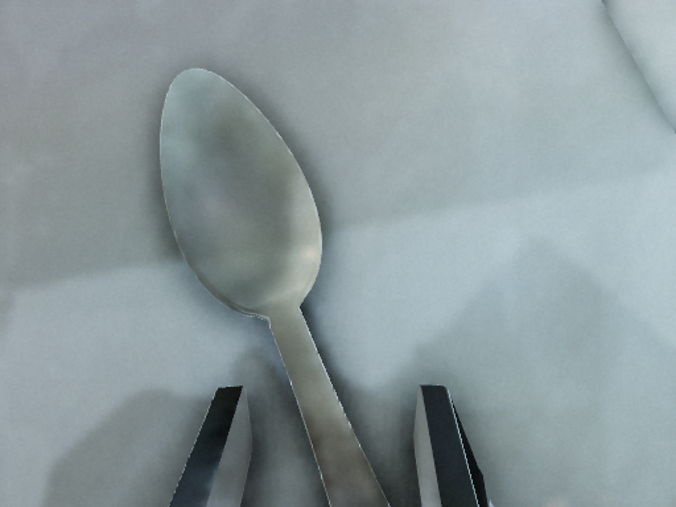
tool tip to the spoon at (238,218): 5.7 centimeters
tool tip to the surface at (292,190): 5.9 centimeters
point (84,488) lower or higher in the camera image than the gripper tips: lower
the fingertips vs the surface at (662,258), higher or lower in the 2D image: lower
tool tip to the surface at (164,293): 5.4 centimeters
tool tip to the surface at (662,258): 10.1 centimeters
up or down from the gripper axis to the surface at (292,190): up
